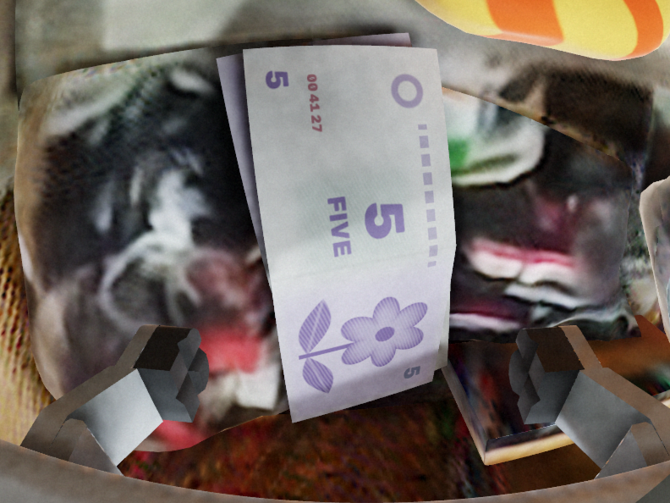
Query: Which of these is closer to the viewer: point (528, 170) or point (500, 0)?
Options: point (528, 170) | point (500, 0)
Result: point (500, 0)
Query: Would you say point (321, 271) lies more than 30cm from where the camera is?
Options: No | Yes
Result: No
Query: The banknote @ (386, 147) is how far from the camera?
Options: 12cm | 6cm
Result: 12cm
